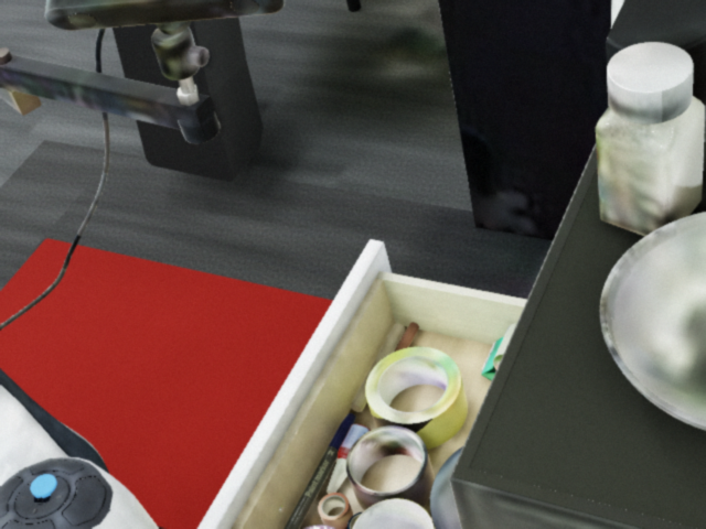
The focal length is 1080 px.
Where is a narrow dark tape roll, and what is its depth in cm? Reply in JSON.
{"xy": [393, 443], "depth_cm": 118.0}
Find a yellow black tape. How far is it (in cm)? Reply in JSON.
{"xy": [436, 370], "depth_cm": 122.6}
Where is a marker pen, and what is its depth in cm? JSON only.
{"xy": [314, 485], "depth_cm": 117.3}
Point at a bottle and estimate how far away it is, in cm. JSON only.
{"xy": [652, 155], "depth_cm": 52.8}
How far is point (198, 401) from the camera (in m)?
2.25
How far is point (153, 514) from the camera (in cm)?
207.3
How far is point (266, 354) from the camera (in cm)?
231.0
